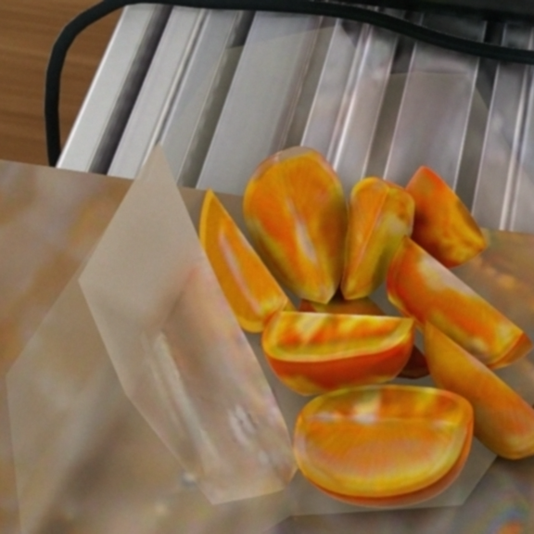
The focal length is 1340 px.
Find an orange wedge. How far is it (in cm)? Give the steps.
Pixel: (288, 212)
Edges: (276, 153), (326, 303)
Apparent size = sqrt((326 - 276)^2 + (303 - 153)^2) = 158 px
Actual size: about 6.6 cm
Distance = focal length * actual size / apparent size = 1340 * 6.6 / 158 = 56.0 cm
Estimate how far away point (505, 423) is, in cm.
49.7
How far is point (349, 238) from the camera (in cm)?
55.0
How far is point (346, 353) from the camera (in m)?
0.493
